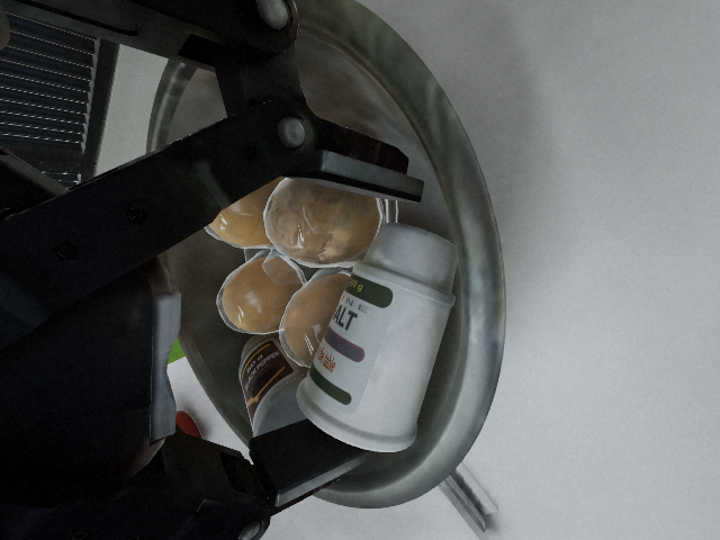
If I'm looking through this camera, how far away is the white toy salt shaker @ (405,266)?
(A) 9 centimeters
(B) 5 centimeters

A

Compare the depth of point (601,164) and point (168,446). Which is farther?
(A) point (168,446)
(B) point (601,164)

B

Checking: how far is the white toy salt shaker @ (405,266) from point (681,83)?
(A) 11 centimeters
(B) 18 centimeters

A

Need to know the nearer one: point (371,181) or point (593,483).
(A) point (593,483)
(B) point (371,181)

B

In this picture, how far from the camera is point (72,495)?
(A) 5 centimeters
(B) 3 centimeters

A

